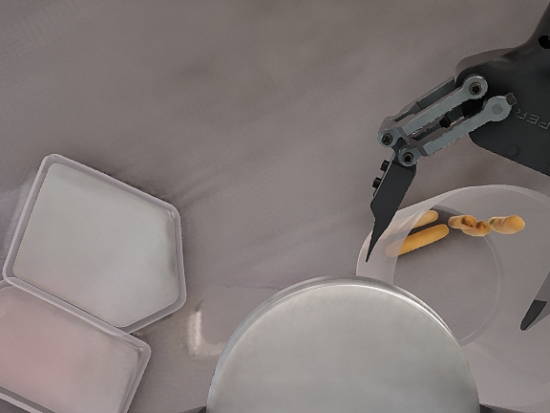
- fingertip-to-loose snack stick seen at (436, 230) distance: 169 mm.
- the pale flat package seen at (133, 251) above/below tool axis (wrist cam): Up by 50 mm.
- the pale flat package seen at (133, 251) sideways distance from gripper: Left by 115 mm.
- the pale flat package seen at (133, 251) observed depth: 366 mm.
